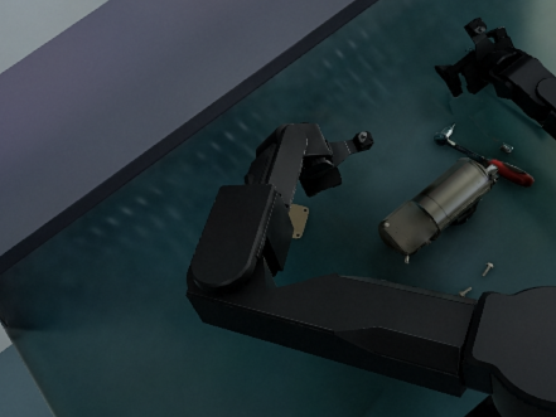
<question>Which one is closer to the lens, the surface at (354, 129) or the surface at (182, 397), in this image?</question>
<answer>Pretty sure it's the surface at (182, 397).</answer>
<question>In terms of depth, which comes first from the camera: the surface at (54, 383) or the surface at (498, 377)?</question>
<answer>The surface at (498, 377), I think.</answer>
<question>How far apart, point to point, are the surface at (54, 383) and the red handled ratchet wrench at (440, 140) in mm?</question>
<answer>It comes to 891 mm.</answer>
<question>How far back from the lens is the red handled ratchet wrench at (440, 140) in mm?</question>
<answer>Somewhere near 1268 mm.</answer>
<question>Judge whether the surface at (494, 59) lies more than 500 mm away from the camera.</question>
<answer>Yes.</answer>
<question>depth from camera for the surface at (465, 295)
In mm, please.</question>
<answer>1173 mm from the camera.</answer>
